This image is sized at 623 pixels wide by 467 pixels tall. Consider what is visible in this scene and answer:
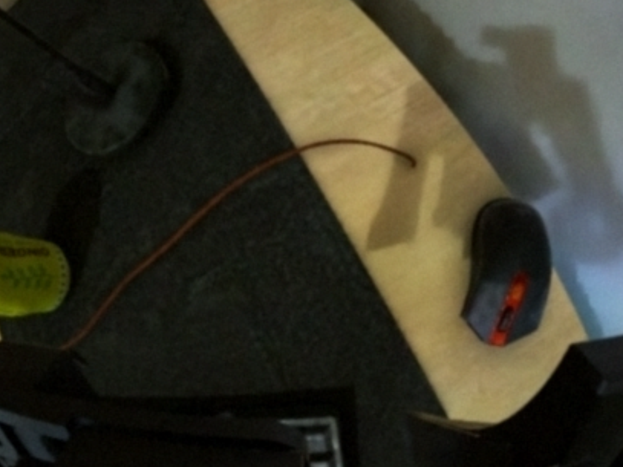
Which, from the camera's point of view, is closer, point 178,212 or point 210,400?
point 210,400

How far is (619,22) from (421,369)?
0.498 m

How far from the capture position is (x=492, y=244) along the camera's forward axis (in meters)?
0.243

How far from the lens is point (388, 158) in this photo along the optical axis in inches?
11.52

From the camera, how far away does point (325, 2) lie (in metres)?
0.320

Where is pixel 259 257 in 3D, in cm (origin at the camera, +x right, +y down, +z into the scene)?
(-4.1, 1.9, 29.2)

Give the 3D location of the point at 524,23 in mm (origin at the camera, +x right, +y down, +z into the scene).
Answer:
(357, -359, 494)

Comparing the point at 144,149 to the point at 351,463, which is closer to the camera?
the point at 351,463

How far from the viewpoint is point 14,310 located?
0.241 meters

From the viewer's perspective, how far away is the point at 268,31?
32.3 cm

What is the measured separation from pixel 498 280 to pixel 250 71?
272 mm

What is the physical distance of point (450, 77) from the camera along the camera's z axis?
0.850 metres

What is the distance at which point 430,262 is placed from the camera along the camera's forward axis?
0.912 feet

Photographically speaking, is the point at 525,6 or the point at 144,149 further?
the point at 525,6

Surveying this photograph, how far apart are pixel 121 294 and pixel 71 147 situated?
0.564 ft

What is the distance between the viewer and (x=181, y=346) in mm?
292

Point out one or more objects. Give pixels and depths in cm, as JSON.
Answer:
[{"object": "black computer mouse", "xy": [512, 287], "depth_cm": 23.4}, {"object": "desk lamp", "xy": [112, 117], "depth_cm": 30.4}]

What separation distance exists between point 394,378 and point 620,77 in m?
0.512
